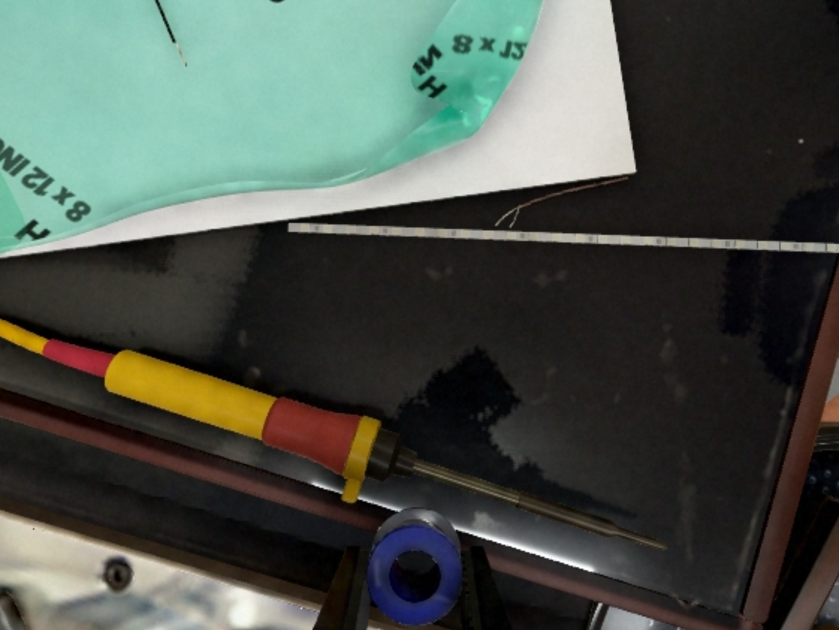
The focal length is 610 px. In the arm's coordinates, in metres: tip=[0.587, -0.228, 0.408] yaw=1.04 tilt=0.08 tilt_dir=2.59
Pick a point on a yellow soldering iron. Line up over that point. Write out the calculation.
Yellow soldering iron: pixel (281, 425)
Going straight down, the gripper lands at: (420, 394)
Offset right in the picture ≈ -0.044 m
Offset up in the picture ≈ 0.049 m (as if seen from straight overhead; perspective puts the point's pixel below the landing spot)
Picture right, in the arm's axes = (cos(yaw), sin(yaw)) = (cos(1.04), sin(1.04)) = (0.506, 0.862)
Picture up, in the arm's axes = (-sin(yaw), cos(yaw)) = (-0.862, 0.506)
Move = offset right * picture right + offset up * picture up = -0.044 * (0.506, 0.862) + 0.049 * (-0.862, 0.506) = (-0.065, -0.013) m
Goal = tip + move = (0.587, -0.228) + (-0.065, -0.013) = (0.522, -0.241) m
Distance to move = sqrt((-0.065)^2 + (-0.013)^2) = 0.066 m
Already lined up (within 0.02 m)? 0.066 >= 0.02, so no
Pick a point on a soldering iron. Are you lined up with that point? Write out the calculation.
Soldering iron: pixel (84, 355)
Going straight down, the gripper lands at: (420, 394)
Offset right in the picture ≈ -0.114 m
Offset up in the picture ≈ 0.072 m
Picture right, in the arm's axes = (cos(yaw), sin(yaw)) = (cos(1.04), sin(1.04)) = (0.506, 0.862)
Picture up, in the arm's axes = (-sin(yaw), cos(yaw)) = (-0.862, 0.506)
Move = offset right * picture right + offset up * picture up = -0.114 * (0.506, 0.862) + 0.072 * (-0.862, 0.506) = (-0.120, -0.062) m
Goal = tip + move = (0.587, -0.228) + (-0.120, -0.062) = (0.467, -0.290) m
Distance to move = sqrt((-0.120)^2 + (-0.062)^2) = 0.135 m
Lined up (within 0.02 m)? 0.135 >= 0.02, so no
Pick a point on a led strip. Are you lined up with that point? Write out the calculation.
Led strip: pixel (678, 240)
Going straight down, the gripper lands at: (420, 394)
Offset right in the picture ≈ 0.097 m
Offset up in the picture ≈ 0.111 m
Picture right, in the arm's axes = (cos(yaw), sin(yaw)) = (cos(1.04), sin(1.04)) = (0.506, 0.862)
Picture up, in the arm's axes = (-sin(yaw), cos(yaw)) = (-0.862, 0.506)
Move = offset right * picture right + offset up * picture up = 0.097 * (0.506, 0.862) + 0.111 * (-0.862, 0.506) = (-0.047, 0.140) m
Goal = tip + move = (0.587, -0.228) + (-0.047, 0.140) = (0.540, -0.088) m
Distance to move = sqrt((-0.047)^2 + 0.140^2) = 0.148 m
Lined up (within 0.02 m)? 0.148 >= 0.02, so no
